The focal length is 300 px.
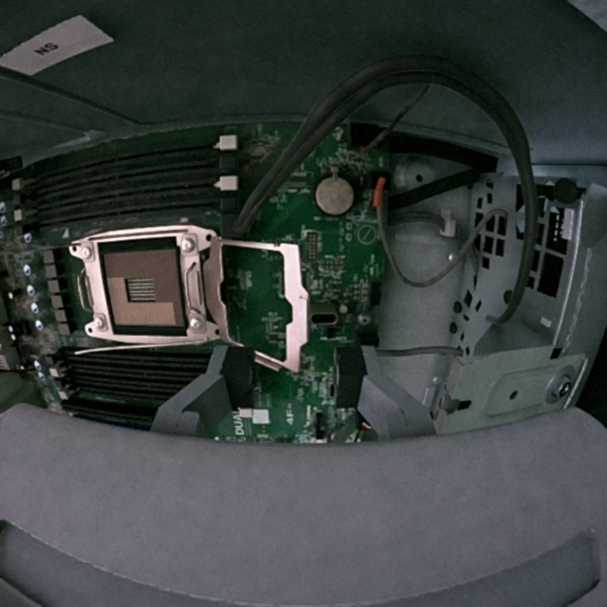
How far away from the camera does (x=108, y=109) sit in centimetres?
9.1

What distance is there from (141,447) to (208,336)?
0.117 meters

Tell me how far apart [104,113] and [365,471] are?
0.160 metres

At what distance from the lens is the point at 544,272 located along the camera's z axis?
120 millimetres

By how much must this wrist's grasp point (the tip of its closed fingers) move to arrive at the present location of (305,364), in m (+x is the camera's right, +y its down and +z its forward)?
(0.005, 0.018, 0.071)

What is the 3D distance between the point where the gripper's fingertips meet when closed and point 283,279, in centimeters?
6.3

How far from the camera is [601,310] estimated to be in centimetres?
10.0

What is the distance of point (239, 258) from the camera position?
16.3cm

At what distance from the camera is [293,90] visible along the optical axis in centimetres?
9.9

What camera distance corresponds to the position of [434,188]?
0.159m

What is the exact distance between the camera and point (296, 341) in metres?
0.131

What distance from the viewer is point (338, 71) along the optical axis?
0.079 metres

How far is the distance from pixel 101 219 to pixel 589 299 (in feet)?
0.846

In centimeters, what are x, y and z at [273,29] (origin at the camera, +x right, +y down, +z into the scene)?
(-0.7, -6.7, 5.3)

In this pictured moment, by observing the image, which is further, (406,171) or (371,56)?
(406,171)

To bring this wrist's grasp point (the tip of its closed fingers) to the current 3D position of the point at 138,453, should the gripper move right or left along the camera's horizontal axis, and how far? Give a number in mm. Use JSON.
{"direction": "left", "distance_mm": 36}

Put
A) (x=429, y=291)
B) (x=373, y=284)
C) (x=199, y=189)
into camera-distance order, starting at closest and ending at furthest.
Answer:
(x=199, y=189), (x=373, y=284), (x=429, y=291)

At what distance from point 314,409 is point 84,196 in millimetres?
201

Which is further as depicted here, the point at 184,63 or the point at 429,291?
the point at 429,291

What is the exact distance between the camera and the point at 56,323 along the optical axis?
17.1 cm

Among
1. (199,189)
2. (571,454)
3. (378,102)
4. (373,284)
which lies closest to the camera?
(571,454)

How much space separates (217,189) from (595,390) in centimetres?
23.0

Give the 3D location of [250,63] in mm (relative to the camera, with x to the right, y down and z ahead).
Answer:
(-16, -74, 72)

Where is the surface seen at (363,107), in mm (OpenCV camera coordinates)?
(27, -89, 117)

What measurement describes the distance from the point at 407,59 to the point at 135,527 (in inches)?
4.63

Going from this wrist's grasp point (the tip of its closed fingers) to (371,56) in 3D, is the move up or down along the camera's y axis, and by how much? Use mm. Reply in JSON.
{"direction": "up", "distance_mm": 92}

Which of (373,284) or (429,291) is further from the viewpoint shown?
(429,291)
